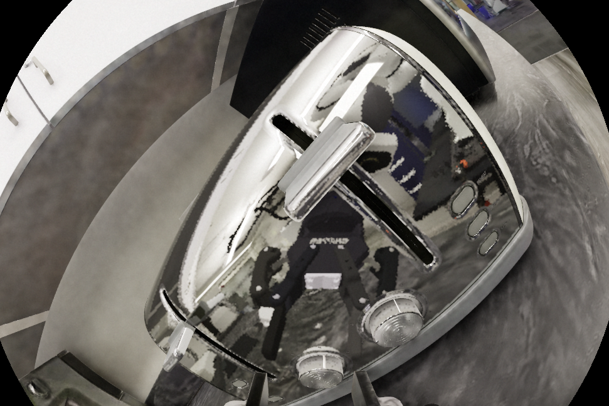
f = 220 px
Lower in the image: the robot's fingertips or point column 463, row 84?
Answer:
the robot's fingertips
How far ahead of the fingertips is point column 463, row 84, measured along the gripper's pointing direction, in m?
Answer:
0.065 m
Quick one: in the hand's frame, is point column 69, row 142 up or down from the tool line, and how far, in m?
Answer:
0.233 m up
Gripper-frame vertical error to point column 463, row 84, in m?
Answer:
0.287 m up
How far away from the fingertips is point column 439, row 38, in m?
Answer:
0.366 m
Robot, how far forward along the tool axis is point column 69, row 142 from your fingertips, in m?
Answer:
0.068 m
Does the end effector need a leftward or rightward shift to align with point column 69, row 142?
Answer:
left
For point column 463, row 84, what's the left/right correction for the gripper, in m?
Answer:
0.206 m to the right
